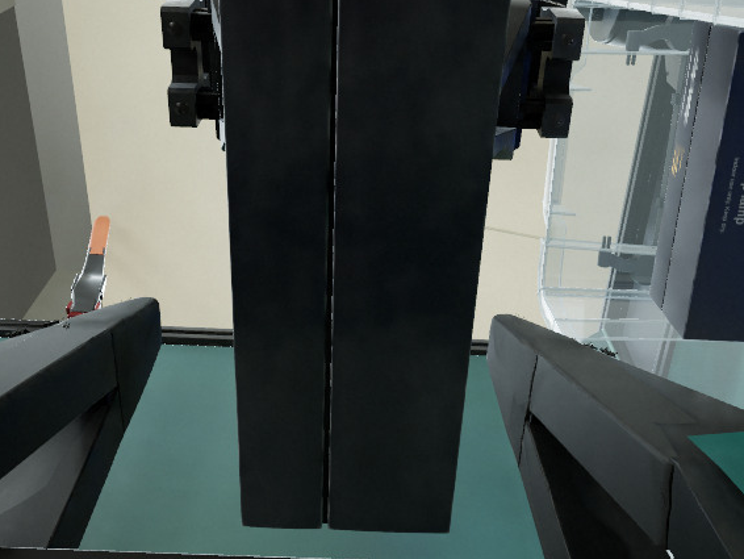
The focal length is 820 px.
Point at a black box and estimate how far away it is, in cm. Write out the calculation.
Pixel: (338, 154)
Opposite edges: (227, 203), (486, 212)
Size in pixels = sqrt((486 - 227)^2 + (212 - 203)^2) = 259 px
Real size ≈ 5.1 cm
Depth = focal length * real size / size in pixels = 820 * 5.1 / 259 = 16.1 cm
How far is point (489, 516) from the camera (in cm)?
65.1
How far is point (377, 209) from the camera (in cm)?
16.3
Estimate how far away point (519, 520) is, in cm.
64.7
